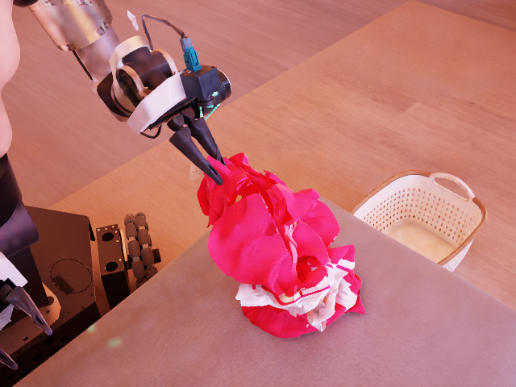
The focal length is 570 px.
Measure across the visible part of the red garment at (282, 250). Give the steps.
Actual span ~ 21.0 cm
Edge pixels: (200, 207), (340, 280)
Apparent span = sqrt((340 - 200)**2 + (280 - 207)**2) = 158 px
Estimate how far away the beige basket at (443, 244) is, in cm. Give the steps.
Actual span ~ 23.8 cm
Edge pixels: (381, 183), (474, 236)
Apparent span = sqrt((474 - 381)**2 + (236 - 183)**2) = 107 px
Depth = focal length * actual span / apparent span = 570 * 23.8 / 107 = 126.8 cm
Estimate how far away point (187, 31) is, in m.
2.241
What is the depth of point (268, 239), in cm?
65.2
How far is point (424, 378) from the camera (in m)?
0.719
